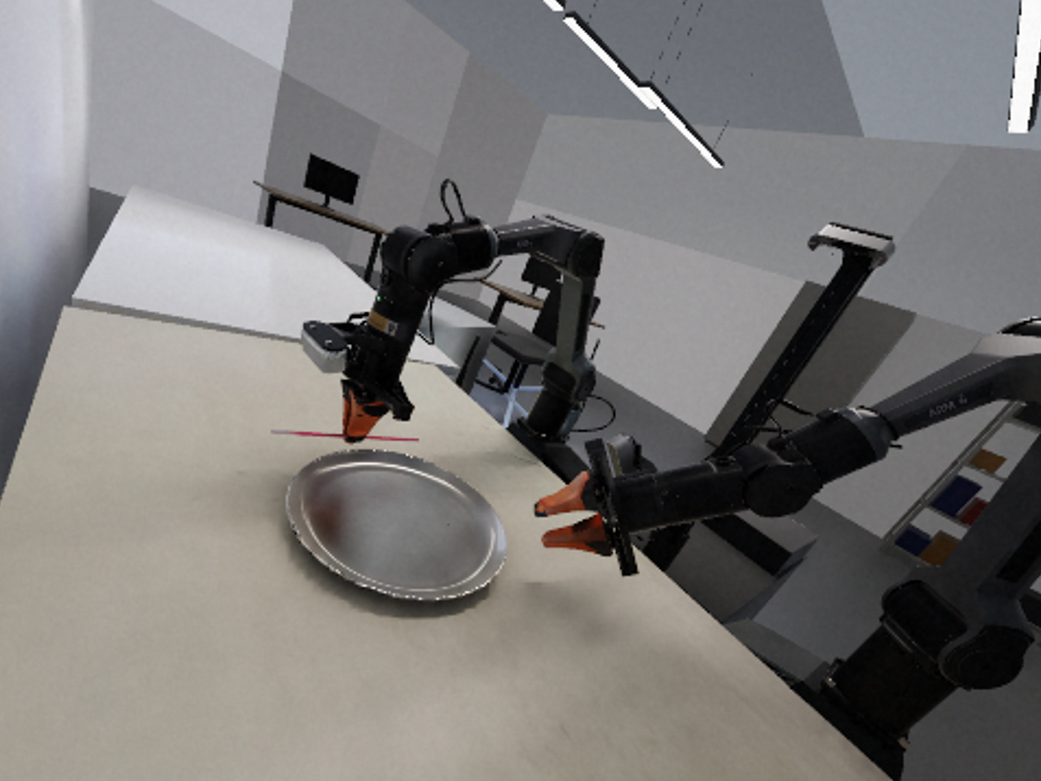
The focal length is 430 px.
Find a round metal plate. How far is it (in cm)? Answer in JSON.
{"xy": [422, 539], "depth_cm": 49.6}
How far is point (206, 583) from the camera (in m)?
0.352
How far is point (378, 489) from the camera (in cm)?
54.9
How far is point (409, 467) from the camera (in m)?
0.616
